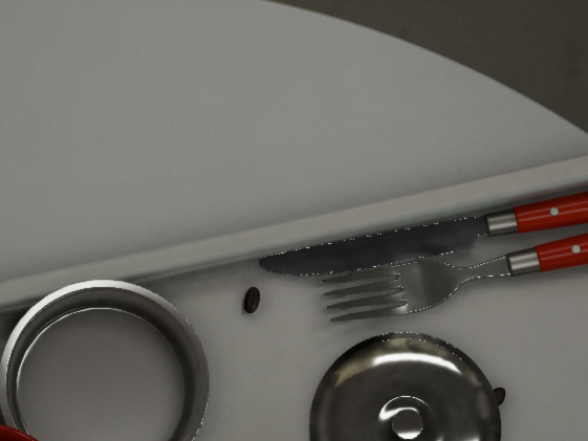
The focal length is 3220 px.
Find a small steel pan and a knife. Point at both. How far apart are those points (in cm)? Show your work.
Small steel pan: pixel (104, 422), depth ~ 155.1 cm
Knife: pixel (347, 252), depth ~ 157.1 cm
Offset in the image plane ~ 14.4 cm
Depth offset = 157.1 - 155.1 = 2.0 cm
Distance = sqrt(offset in the image plane**2 + depth offset**2) = sqrt(14.4**2 + 2.0**2) = 14.5 cm
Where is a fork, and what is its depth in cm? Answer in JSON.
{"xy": [423, 290], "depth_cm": 157.2}
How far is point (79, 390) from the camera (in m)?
1.553
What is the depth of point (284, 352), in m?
1.565
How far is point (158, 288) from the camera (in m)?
1.566
